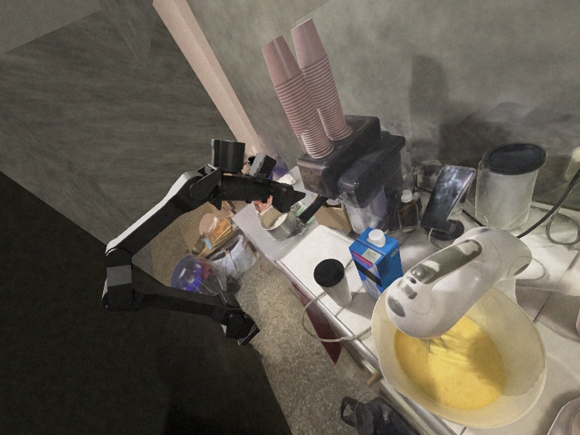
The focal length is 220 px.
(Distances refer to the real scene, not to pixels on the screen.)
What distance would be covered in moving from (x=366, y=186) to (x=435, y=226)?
24.6cm

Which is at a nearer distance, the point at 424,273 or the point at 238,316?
the point at 424,273

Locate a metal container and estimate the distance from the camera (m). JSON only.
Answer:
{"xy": [272, 221], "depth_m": 1.256}

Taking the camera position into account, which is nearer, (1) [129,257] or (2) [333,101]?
(1) [129,257]

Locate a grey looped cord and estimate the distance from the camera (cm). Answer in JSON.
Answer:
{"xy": [572, 244], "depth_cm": 45.9}

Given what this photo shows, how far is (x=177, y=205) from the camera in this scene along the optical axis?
427 mm

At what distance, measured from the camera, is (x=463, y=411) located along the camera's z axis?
13.57 inches

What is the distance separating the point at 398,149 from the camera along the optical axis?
23.35 inches

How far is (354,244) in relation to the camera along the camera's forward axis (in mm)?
496

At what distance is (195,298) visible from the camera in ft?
1.750

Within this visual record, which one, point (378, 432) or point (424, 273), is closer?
point (424, 273)

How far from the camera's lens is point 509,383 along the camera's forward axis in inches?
13.62

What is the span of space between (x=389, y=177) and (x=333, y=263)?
286mm

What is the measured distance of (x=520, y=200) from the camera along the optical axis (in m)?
0.511

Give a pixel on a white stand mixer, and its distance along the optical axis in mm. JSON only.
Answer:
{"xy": [421, 311], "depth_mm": 299}

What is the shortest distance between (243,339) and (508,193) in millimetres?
773

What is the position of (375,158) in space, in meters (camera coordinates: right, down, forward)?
(0.227, -0.159, 0.584)

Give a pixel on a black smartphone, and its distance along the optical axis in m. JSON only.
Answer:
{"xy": [450, 210], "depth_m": 0.575}

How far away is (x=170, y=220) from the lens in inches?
16.99

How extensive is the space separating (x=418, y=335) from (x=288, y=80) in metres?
0.571

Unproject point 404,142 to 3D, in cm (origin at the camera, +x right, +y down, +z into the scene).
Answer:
(31.6, -20.7, 60.3)
